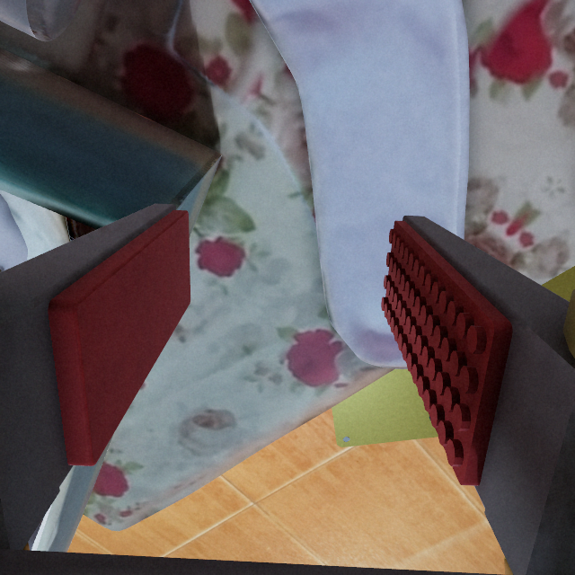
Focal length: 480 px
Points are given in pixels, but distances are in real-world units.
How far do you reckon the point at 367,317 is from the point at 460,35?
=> 14.3 cm
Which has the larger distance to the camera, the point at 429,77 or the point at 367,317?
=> the point at 367,317
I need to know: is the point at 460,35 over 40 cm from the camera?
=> no
